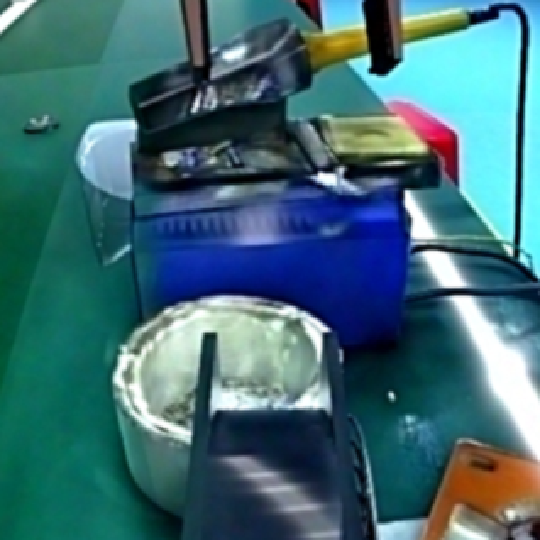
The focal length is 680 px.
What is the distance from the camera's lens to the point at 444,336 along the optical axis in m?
0.39

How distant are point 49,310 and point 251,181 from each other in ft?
0.53

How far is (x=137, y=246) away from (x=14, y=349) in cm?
11.3

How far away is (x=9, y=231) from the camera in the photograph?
19.72 inches

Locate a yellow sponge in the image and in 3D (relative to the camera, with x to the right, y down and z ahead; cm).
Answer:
(395, 146), at (6.7, -6.7, 35.9)

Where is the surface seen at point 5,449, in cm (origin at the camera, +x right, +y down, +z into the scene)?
(-13.3, 8.8, 31.2)

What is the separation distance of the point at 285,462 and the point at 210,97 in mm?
212

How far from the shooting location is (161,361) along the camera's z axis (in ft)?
1.05

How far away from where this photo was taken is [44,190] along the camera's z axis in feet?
1.84

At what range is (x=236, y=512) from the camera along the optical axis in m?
0.14

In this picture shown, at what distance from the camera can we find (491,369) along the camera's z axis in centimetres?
36.2

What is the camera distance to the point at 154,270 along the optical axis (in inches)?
13.26

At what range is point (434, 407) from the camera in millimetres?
338

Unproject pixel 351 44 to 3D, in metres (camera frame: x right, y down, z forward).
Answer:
(0.042, -0.118, 0.338)
